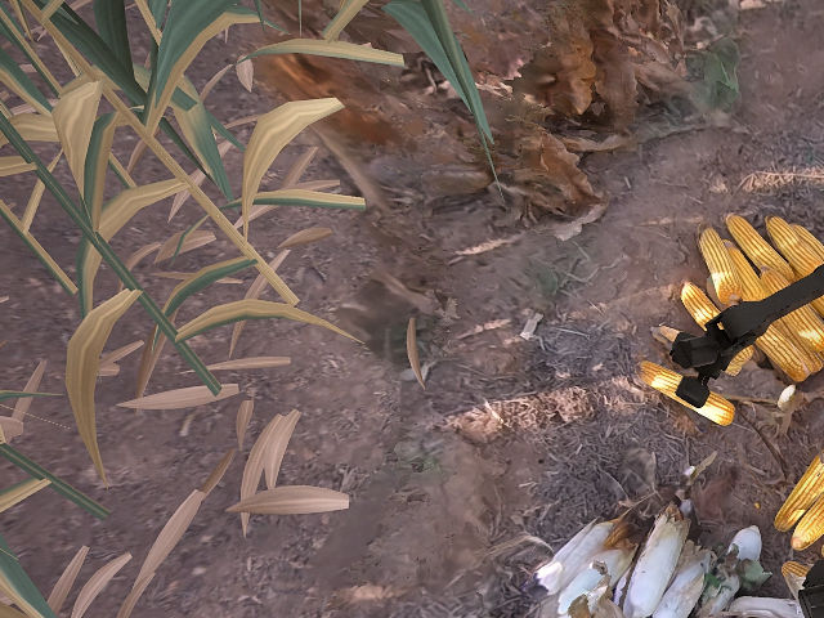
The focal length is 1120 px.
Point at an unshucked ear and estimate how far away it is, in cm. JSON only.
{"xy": [698, 572], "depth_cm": 220.9}
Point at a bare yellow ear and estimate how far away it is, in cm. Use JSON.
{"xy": [711, 247], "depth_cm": 254.4}
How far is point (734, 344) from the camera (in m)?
2.160
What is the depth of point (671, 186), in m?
2.667
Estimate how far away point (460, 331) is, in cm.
259.7
